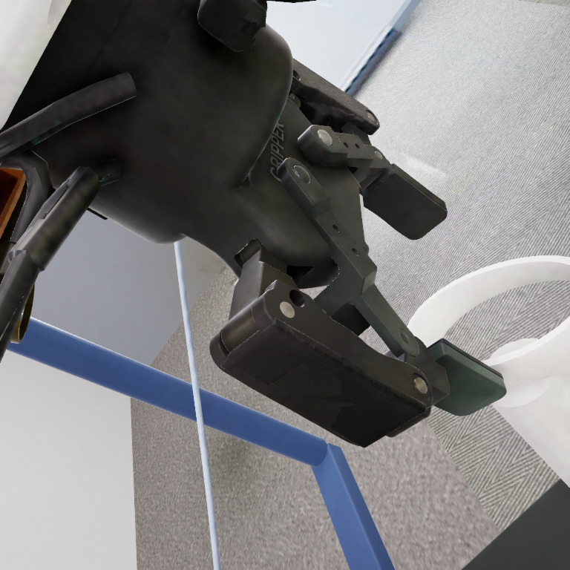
| 3D dist pixel (41, 139) to pixel (136, 84) (mm) | 26 |
| camera depth of pixel (378, 164) (mm) | 241 |
| pixel (41, 139) depth (mm) | 126 |
| distance camera to pixel (134, 140) (mm) | 142 |
| pixel (242, 174) camera depth (mm) | 154 |
